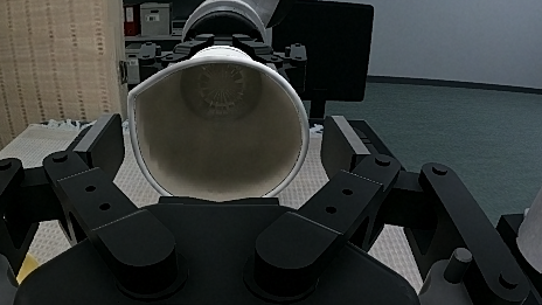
[request] Camera-to-white cup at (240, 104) range, in inches? Number only.
[reply] 9.1
[request] What lateral correction lines the TCP up with the white cup, in inches? Number only. Use signs: + is right.
[reply] +0.4
